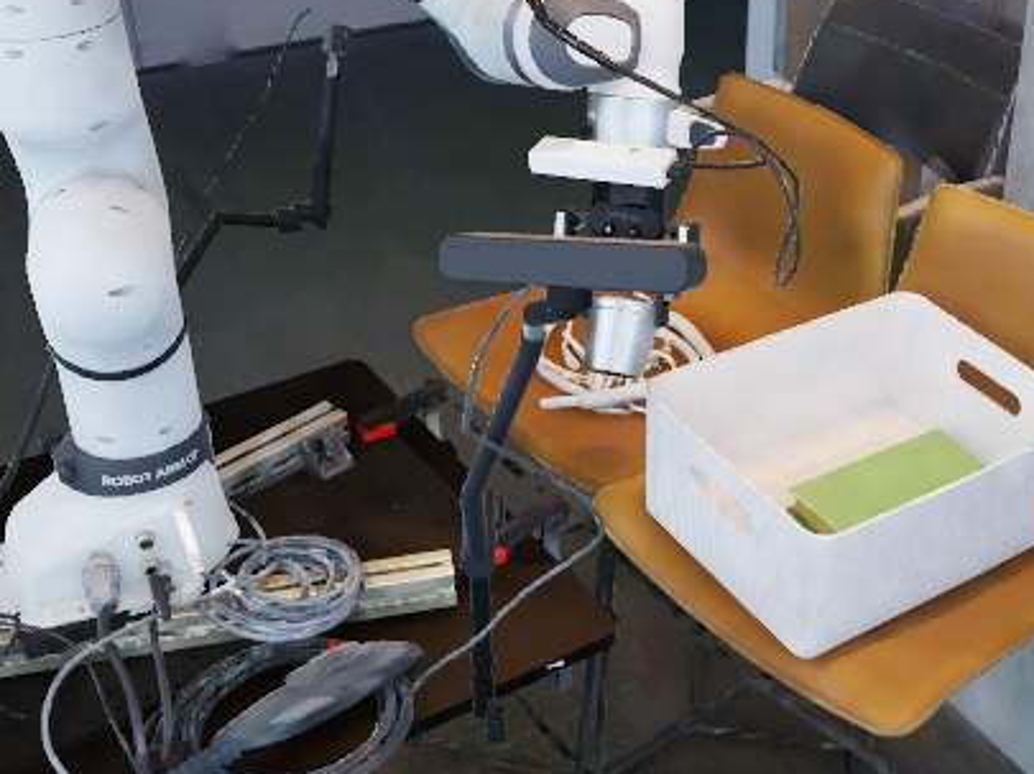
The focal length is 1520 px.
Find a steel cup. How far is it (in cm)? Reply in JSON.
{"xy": [611, 323], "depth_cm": 145.0}
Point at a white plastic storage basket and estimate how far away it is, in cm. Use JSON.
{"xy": [833, 374], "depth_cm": 172.3}
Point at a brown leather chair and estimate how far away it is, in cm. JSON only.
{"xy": [910, 662], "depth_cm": 143.9}
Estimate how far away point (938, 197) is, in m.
1.748
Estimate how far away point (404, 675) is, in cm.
137.7
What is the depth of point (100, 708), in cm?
133.1
